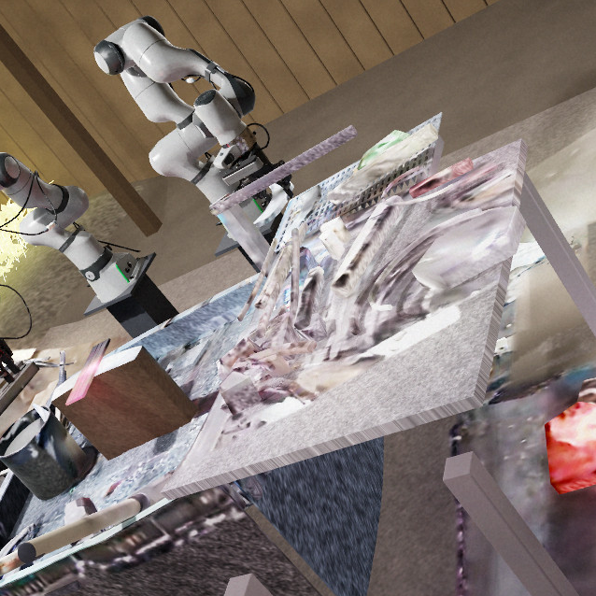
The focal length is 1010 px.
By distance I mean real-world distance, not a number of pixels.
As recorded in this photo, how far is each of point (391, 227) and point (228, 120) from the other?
22.23 inches

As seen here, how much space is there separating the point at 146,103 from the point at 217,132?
0.423 m

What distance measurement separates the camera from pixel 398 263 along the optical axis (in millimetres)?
2222

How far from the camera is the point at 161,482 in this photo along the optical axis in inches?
95.93

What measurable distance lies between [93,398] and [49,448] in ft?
0.744

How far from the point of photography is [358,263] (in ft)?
7.488

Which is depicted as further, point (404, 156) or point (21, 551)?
point (404, 156)

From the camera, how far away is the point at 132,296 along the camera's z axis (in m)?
3.455

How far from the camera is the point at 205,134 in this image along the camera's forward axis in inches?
106.88

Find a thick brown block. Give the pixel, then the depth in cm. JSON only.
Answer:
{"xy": [126, 415], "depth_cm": 277.6}

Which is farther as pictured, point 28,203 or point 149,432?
point 28,203

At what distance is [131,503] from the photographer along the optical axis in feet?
7.752

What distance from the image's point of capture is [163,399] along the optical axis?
2.725 metres

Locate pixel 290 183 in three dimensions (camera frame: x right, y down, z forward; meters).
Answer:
(-0.022, -0.313, 2.756)

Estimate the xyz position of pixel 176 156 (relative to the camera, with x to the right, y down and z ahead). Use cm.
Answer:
(-36.2, -42.0, 299.4)

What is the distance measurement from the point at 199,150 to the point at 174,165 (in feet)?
0.287

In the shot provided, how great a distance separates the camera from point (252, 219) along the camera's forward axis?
3102 millimetres

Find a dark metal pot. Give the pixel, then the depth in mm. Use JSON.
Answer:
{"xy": [27, 450], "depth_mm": 2817}

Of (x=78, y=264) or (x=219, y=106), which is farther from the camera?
(x=78, y=264)

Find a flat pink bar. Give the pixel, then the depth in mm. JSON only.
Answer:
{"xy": [97, 356], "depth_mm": 2790}
